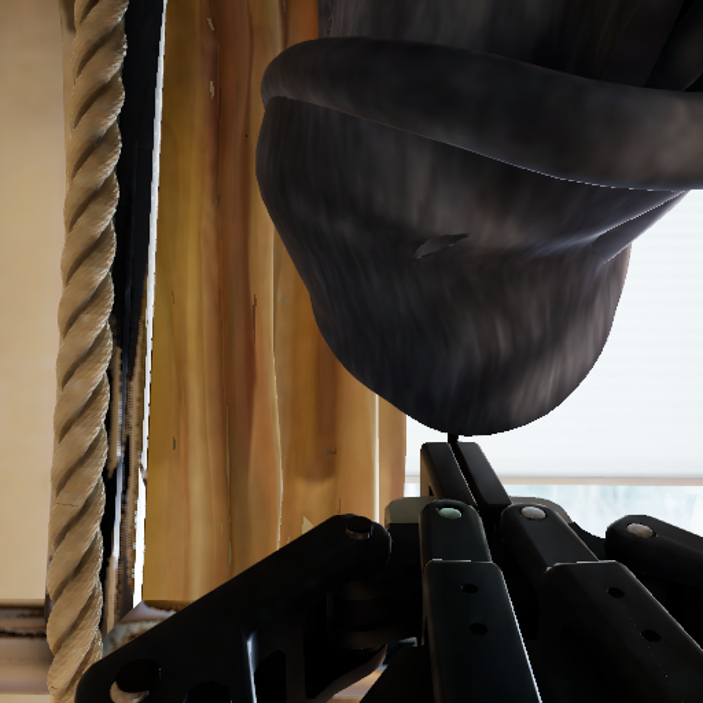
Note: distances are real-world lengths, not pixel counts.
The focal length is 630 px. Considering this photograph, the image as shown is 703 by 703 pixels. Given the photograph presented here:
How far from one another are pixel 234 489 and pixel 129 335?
2.705ft

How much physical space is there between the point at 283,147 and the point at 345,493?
2.472 feet

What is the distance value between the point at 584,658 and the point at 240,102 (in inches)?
37.21

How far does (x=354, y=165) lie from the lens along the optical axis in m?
0.104

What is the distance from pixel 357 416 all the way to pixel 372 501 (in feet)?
0.379

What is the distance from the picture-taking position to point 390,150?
0.309ft

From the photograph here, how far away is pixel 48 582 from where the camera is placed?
141 mm

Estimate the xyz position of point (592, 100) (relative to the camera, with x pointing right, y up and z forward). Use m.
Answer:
(0.027, 0.028, 0.070)

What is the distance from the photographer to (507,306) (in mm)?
106

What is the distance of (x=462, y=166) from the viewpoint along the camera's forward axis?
86mm

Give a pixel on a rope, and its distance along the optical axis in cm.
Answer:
(92, 249), 14.4 cm

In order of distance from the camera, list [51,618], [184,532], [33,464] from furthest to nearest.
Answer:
[33,464] → [184,532] → [51,618]

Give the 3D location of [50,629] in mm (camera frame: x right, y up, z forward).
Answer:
(-67, -62, 140)

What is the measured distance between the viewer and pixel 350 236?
11.7 centimetres

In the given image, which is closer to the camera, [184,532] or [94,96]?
[94,96]

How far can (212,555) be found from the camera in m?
0.889

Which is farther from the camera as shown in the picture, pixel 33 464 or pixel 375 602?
pixel 33 464

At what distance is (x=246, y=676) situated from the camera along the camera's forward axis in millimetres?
81
